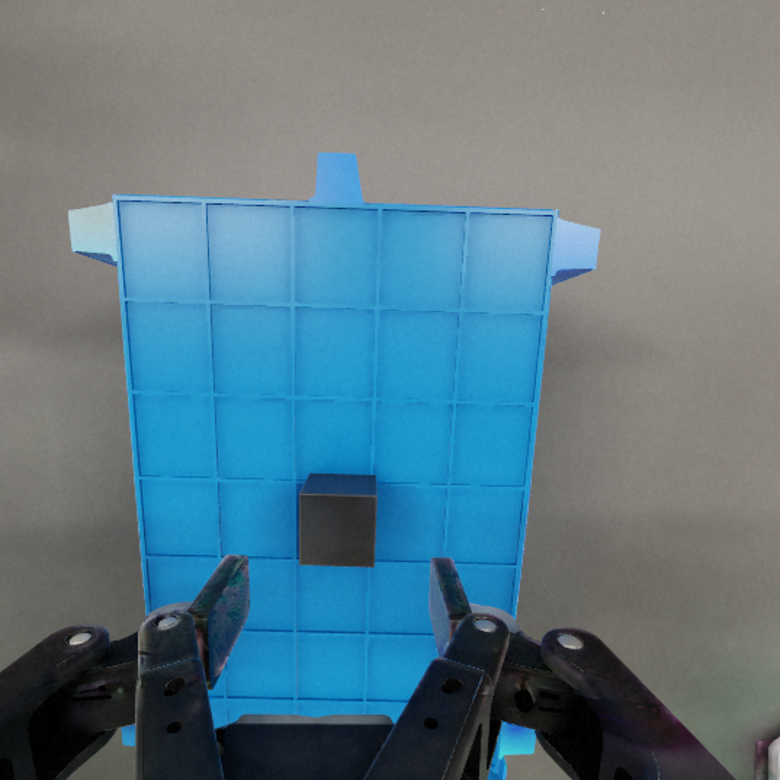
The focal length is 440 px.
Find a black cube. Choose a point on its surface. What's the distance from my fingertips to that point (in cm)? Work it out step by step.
Where the fingertips would meet: at (343, 583), depth: about 16.0 cm
Black cube: at (346, 536), depth: about 20.2 cm
Ahead = object depth - fingertip depth = 20.2 - 16.0 = 4.2 cm
Right of the fingertips: about -0.2 cm
Down from the fingertips: about -0.7 cm
Distance = sqrt(ahead^2 + right^2 + down^2) = sqrt(4.2^2 + (-0.2)^2 + (-0.7)^2) = 4.3 cm
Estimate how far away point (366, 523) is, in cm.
20.1
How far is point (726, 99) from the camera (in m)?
0.33
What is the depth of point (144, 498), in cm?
23.5
